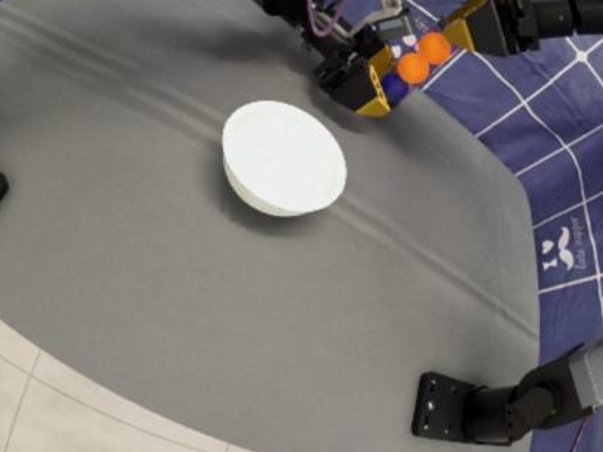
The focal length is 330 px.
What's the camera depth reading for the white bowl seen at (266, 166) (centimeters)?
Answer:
Looks like 32 cm.
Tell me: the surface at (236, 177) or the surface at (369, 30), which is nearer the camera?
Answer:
Pretty sure it's the surface at (236, 177).
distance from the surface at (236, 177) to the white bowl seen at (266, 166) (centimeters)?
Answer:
Approximately 8 cm.
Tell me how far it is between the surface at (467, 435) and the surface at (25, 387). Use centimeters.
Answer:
They're about 101 cm apart.
